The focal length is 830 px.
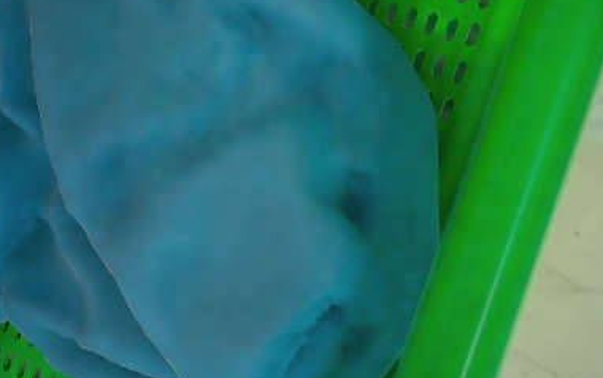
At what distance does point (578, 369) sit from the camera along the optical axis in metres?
0.228

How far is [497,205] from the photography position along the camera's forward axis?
141 mm

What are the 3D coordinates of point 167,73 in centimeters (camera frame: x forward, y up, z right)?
(22.9, 3.2, -3.7)

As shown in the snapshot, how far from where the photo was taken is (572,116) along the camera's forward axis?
0.140 m

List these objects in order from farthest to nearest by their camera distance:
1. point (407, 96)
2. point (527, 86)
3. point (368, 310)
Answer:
point (407, 96), point (368, 310), point (527, 86)

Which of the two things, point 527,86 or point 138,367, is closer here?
point 527,86

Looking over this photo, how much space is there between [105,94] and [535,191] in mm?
132

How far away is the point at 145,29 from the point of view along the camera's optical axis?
232 millimetres

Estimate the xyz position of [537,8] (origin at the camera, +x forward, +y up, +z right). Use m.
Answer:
(0.143, 0.032, 0.041)

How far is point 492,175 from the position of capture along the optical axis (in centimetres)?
14.2

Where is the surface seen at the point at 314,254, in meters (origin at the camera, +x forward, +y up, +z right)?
(0.193, -0.015, 0.003)

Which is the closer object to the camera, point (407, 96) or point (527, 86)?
point (527, 86)

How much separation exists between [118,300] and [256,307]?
5.5cm

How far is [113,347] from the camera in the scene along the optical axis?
0.230m

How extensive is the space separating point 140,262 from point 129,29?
0.219 feet

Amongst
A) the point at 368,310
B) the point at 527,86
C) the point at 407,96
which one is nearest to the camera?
the point at 527,86

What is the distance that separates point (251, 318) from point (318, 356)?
0.019 meters

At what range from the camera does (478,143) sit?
0.147 m

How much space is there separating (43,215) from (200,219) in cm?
7.1

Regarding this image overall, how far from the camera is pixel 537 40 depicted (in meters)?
0.141

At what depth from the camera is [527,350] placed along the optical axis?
9.20 inches

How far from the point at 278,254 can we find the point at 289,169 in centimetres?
2.2

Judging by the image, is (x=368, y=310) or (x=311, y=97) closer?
(x=368, y=310)
